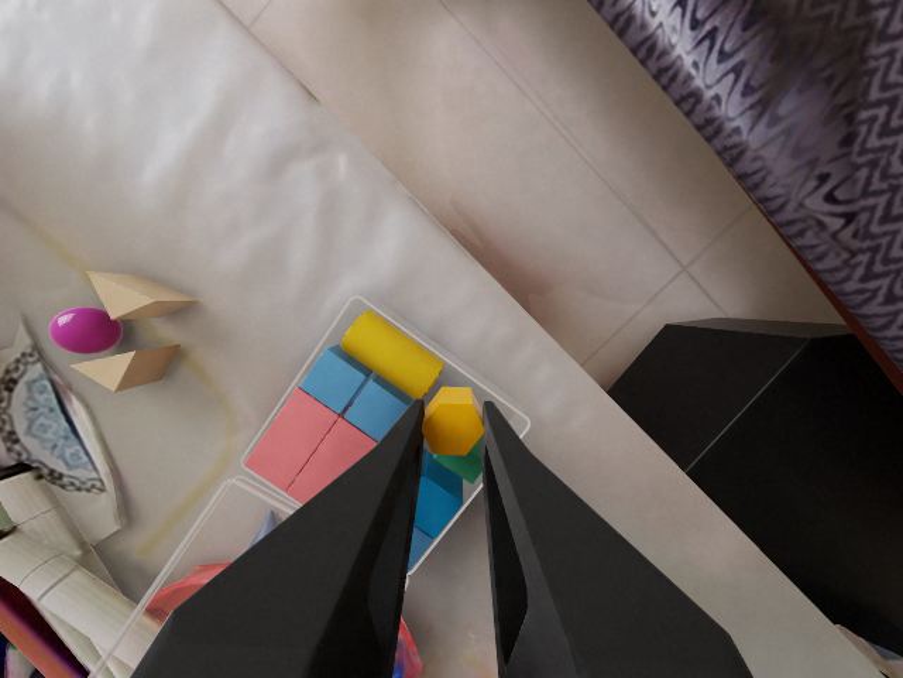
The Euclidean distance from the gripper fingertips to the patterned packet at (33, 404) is 7.8 in.
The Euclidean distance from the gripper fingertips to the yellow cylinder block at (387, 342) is 1.4 in.
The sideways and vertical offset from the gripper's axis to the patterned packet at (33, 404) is 7.7 in to the left and 0.8 in down.
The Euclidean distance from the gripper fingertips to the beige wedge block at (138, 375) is 5.2 in.
